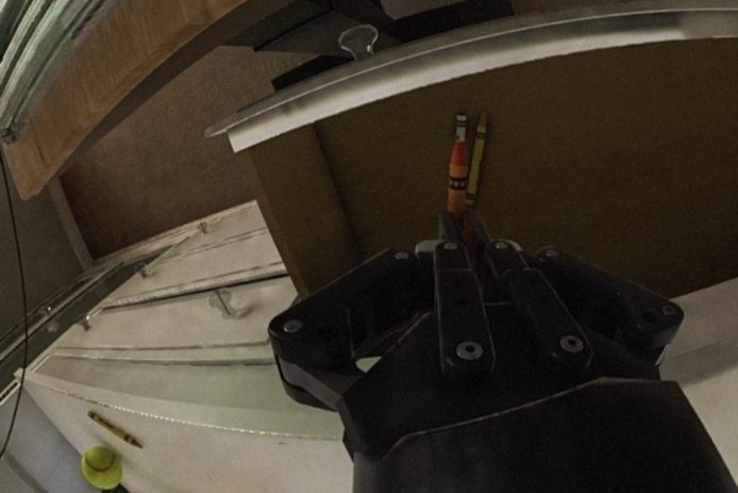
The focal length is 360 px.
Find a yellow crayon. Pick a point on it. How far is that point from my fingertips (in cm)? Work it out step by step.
Where the fingertips would meet: at (457, 228), depth ≈ 17.6 cm
Yellow crayon: at (475, 167), depth ≈ 33.0 cm
Forward = object depth - fingertip depth = 33.0 - 17.6 = 15.4 cm
Right of the fingertips ≈ 3.9 cm
Down from the fingertips ≈ -5.9 cm
Total distance = √(forward² + right² + down²) = √(15.4² + 3.9² + (-5.9)²) = 16.9 cm
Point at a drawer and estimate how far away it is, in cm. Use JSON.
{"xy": [214, 276], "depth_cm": 52.0}
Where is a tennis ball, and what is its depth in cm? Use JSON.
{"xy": [98, 467], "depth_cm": 27.6}
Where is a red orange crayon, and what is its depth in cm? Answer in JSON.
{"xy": [459, 149], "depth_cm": 15.4}
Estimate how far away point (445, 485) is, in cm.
3.7
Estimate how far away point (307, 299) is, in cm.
10.0
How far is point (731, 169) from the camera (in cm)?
28.9
